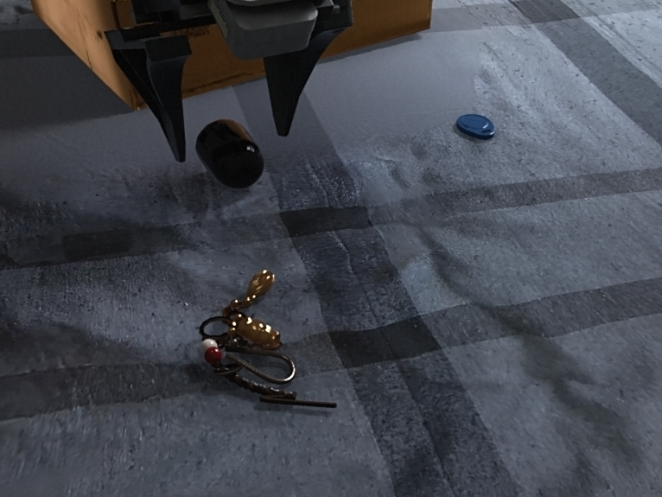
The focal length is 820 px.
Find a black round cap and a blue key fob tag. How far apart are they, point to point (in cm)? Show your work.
Black round cap: pixel (229, 155), depth ≈ 52.0 cm
Blue key fob tag: pixel (486, 129), depth ≈ 63.3 cm
Difference across the image ≈ 17.4 cm
Depth difference = 63.3 - 52.0 = 11.3 cm
Distance = sqrt(difference across the image^2 + depth difference^2) = sqrt(17.4^2 + 11.3^2) = 20.7 cm
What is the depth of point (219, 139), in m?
0.527
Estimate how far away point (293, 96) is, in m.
0.525
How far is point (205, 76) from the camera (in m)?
0.638
